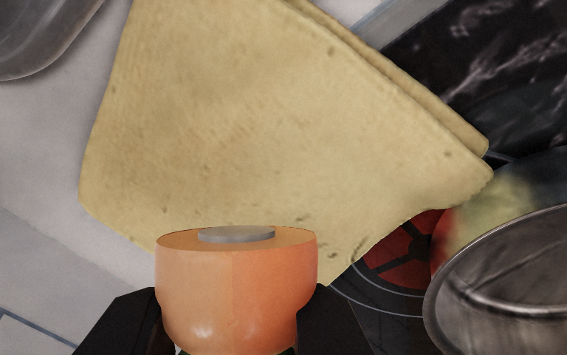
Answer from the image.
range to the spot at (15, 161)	17 centimetres
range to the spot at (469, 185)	13 centimetres
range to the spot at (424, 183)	13 centimetres
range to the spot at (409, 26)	11 centimetres
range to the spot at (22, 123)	16 centimetres
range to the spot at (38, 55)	13 centimetres
